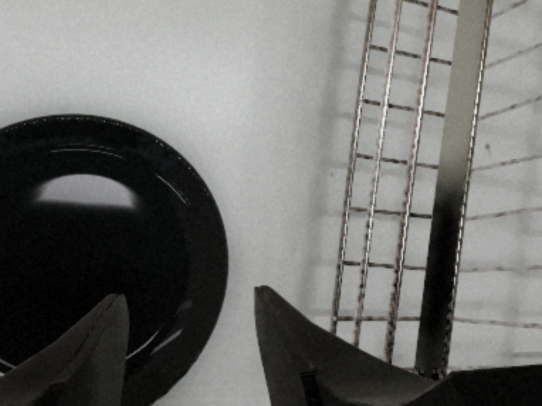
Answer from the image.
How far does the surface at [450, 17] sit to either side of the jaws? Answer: Right 18.2 centimetres
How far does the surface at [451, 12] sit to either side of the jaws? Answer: Right 15.9 centimetres
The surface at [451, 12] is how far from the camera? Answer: 26.0 centimetres
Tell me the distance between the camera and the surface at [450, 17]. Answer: 30.0 centimetres
